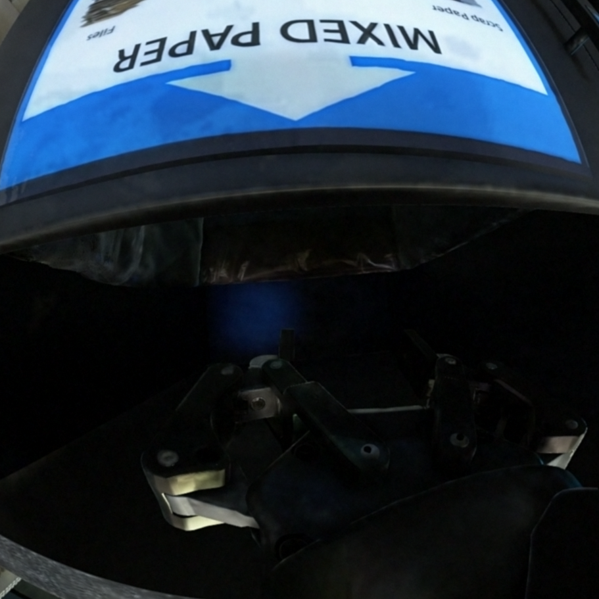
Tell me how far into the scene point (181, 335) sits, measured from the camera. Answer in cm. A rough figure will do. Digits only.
52
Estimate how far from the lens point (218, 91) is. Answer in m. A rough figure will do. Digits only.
0.10
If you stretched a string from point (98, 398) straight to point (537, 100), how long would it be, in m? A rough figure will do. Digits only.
0.40
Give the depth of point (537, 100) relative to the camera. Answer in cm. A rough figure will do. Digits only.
10
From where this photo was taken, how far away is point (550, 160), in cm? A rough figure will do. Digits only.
10
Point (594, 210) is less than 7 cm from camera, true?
Nope.
